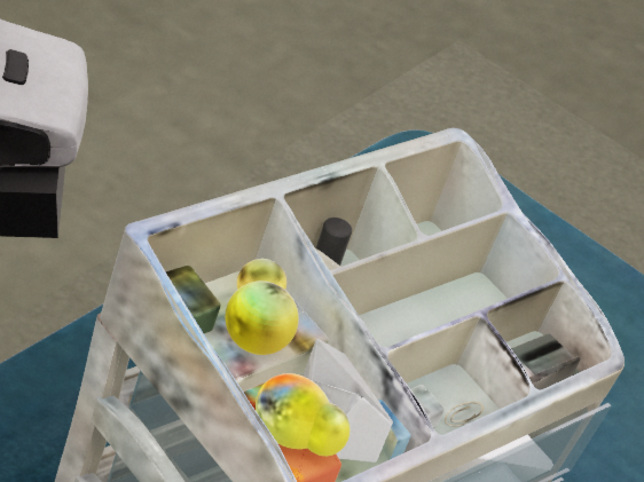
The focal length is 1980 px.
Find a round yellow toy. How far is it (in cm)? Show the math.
Pixel: (257, 311)
Edge pixels: (235, 292), (288, 344)
Span in pixels = sqrt((288 - 235)^2 + (344 - 292)^2) = 74 px
Actual span: about 3.4 cm
Distance = focal length * actual span / span in pixels = 1980 * 3.4 / 74 = 91.0 cm
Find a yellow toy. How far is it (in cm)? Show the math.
Pixel: (297, 416)
Edge pixels: (265, 382), (336, 453)
Span in pixels = sqrt((336 - 265)^2 + (453 - 382)^2) = 100 px
Actual span: about 4.5 cm
Distance = focal length * actual span / span in pixels = 1980 * 4.5 / 100 = 89.1 cm
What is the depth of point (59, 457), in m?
1.133
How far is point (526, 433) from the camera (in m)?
0.963
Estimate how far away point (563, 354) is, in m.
0.997
